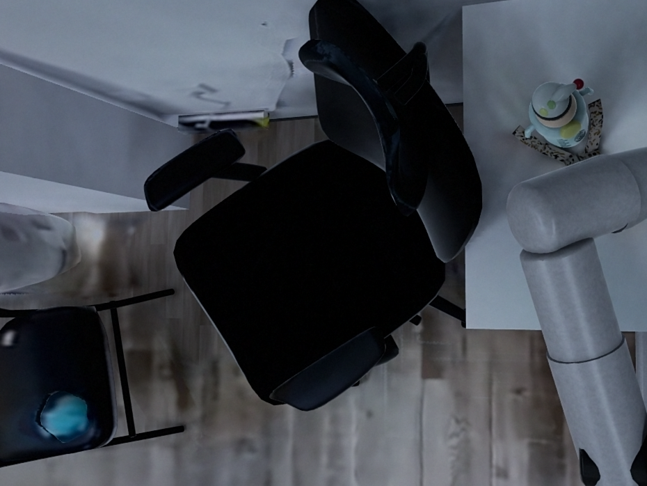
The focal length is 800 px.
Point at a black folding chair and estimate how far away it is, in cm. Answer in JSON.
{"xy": [37, 381], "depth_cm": 220.8}
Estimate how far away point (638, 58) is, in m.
1.386
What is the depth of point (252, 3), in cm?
150.6
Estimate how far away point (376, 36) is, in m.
1.400
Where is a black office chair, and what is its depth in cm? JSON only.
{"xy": [333, 271], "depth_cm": 188.8}
